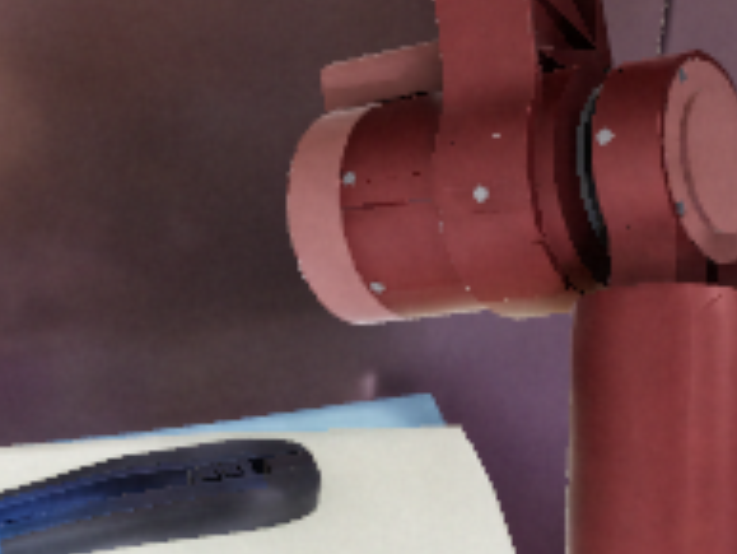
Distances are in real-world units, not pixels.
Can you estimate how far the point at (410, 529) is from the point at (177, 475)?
The distance is about 0.090 meters.

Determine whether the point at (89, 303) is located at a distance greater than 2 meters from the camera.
no

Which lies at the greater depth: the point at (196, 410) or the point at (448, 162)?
The point at (196, 410), I'd say.

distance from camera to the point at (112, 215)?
0.904 meters from the camera.

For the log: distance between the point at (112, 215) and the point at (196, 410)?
About 0.120 meters apart.

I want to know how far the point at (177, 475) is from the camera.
0.761 meters.

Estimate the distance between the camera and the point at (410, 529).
Approximately 0.768 meters.

